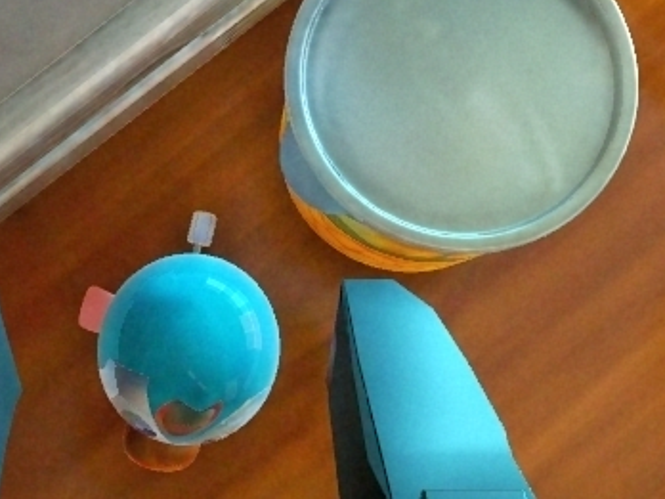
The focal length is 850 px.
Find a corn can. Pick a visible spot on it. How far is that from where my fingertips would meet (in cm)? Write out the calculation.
Where the fingertips would meet: at (171, 334), depth ≈ 13.2 cm
Corn can: at (484, 108), depth ≈ 16.3 cm
Forward = object depth − fingertip depth = 16.3 − 13.2 = 3.1 cm
Right of the fingertips ≈ 5.8 cm
Down from the fingertips ≈ -3.9 cm
Distance = √(forward² + right² + down²) = √(3.1² + 5.8² + (-3.9)²) = 7.6 cm
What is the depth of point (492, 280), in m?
0.210
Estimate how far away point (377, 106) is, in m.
0.163
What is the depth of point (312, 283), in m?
0.210
